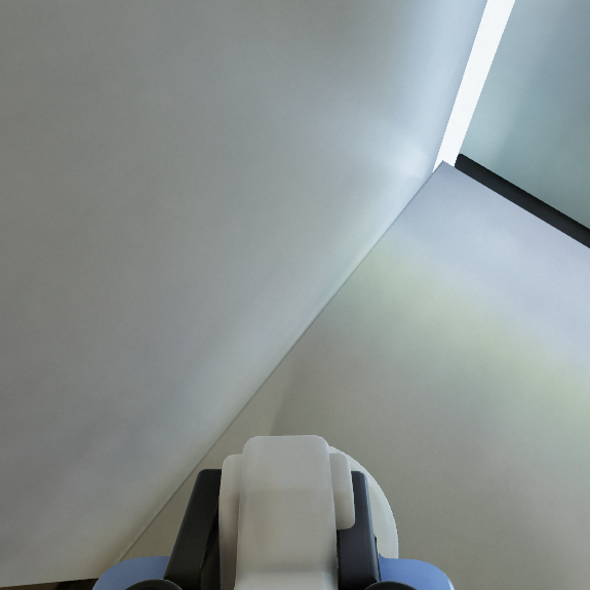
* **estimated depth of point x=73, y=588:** 108.4 centimeters
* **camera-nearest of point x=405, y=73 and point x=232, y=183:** point x=232, y=183
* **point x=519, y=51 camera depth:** 34.5 centimeters
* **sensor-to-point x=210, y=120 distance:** 18.3 centimeters
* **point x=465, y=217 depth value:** 48.5 centimeters
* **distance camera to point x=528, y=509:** 40.2 centimeters
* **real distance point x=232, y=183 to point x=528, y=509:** 30.8 centimeters
